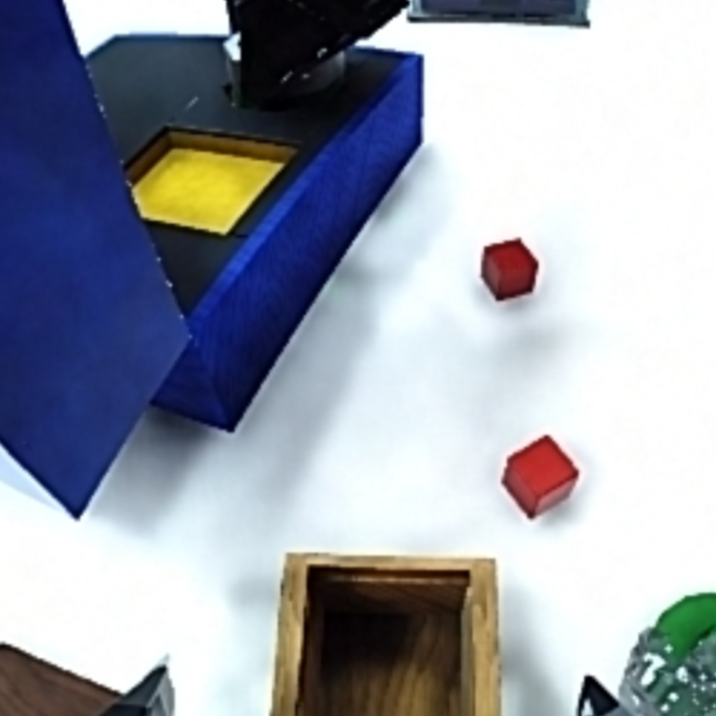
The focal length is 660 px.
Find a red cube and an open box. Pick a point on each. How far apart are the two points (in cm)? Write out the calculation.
Red cube: at (531, 485), depth: about 17.3 cm
Open box: at (368, 685), depth: about 15.6 cm
Gap in the image plane: about 6.4 cm
Depth gap = 17.3 - 15.6 = 1.7 cm
Total distance = sqrt(gap in the image plane^2 + depth gap^2) = sqrt(6.4^2 + 1.7^2) = 6.6 cm
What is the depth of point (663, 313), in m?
0.23
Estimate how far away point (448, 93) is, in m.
0.30
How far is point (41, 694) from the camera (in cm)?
15.2
